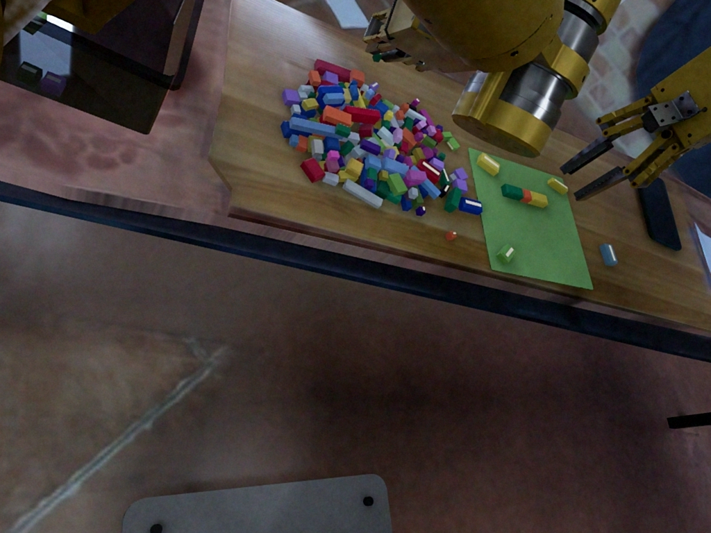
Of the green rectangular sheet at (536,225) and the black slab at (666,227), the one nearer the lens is the green rectangular sheet.
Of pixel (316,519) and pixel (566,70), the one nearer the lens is pixel (566,70).
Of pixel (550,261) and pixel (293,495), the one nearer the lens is pixel (550,261).
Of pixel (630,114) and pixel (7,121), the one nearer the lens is pixel (7,121).
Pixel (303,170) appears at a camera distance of 23 inches.
